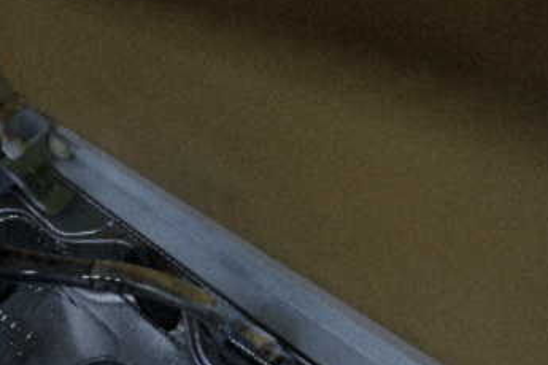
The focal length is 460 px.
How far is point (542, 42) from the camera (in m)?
0.204
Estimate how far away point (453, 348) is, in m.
0.463
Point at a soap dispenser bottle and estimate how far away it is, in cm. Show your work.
Location: (18, 153)
Endpoints: (11, 179), (43, 150)
Size in pixels = √((43 − 11)² + (179 − 150)²) = 43 px
Real size ≈ 7.9 cm
Depth = focal length × real size / size in pixels = 460 × 7.9 / 43 = 84.5 cm
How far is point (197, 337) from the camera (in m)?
0.676
